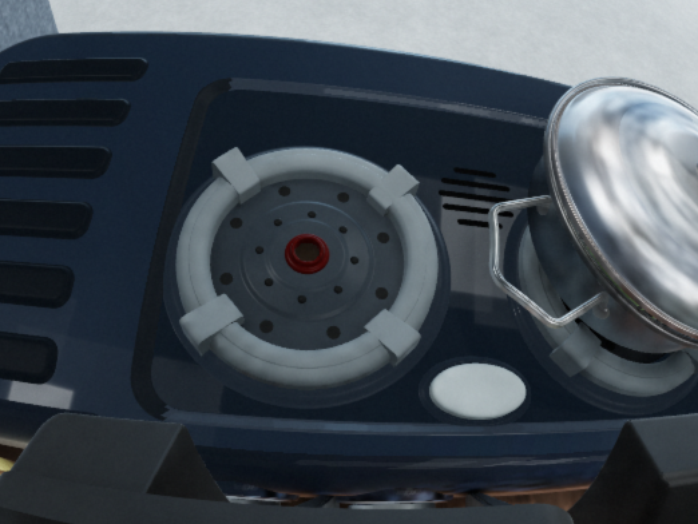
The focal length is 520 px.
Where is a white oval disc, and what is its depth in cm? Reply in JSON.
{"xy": [460, 397], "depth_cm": 14.5}
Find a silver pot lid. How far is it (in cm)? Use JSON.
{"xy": [691, 197], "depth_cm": 12.7}
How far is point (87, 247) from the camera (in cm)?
13.9
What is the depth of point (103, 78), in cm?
16.5
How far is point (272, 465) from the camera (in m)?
0.128
